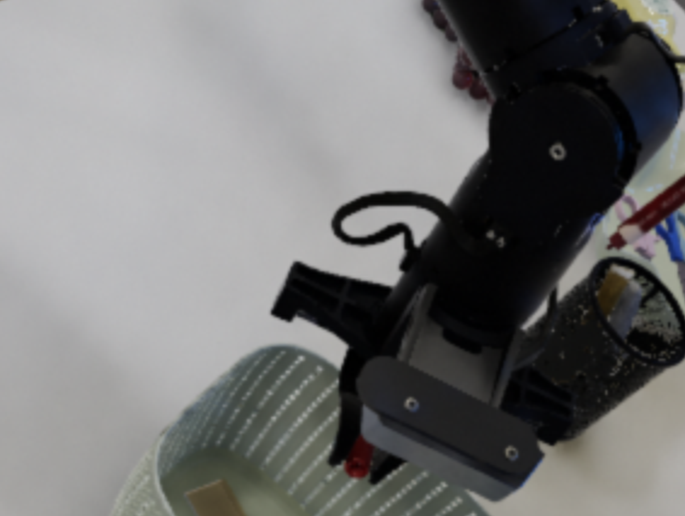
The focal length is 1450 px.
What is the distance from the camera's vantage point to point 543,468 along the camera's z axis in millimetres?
944

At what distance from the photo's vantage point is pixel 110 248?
852mm

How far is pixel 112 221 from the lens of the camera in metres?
0.86

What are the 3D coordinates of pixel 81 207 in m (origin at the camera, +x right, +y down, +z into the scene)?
(-0.153, -0.029, 0.858)

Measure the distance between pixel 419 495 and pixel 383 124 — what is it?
373mm

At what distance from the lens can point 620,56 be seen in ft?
1.79

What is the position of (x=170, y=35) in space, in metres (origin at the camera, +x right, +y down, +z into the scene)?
(-0.116, -0.150, 0.994)

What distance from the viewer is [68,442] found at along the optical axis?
2.483 ft

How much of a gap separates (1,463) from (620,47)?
0.38 meters

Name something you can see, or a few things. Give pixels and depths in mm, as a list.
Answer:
- blue scissors (683, 255): 1156 mm

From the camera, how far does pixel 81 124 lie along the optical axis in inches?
35.35

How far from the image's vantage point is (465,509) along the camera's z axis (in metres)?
0.76

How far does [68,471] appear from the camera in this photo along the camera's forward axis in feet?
2.45
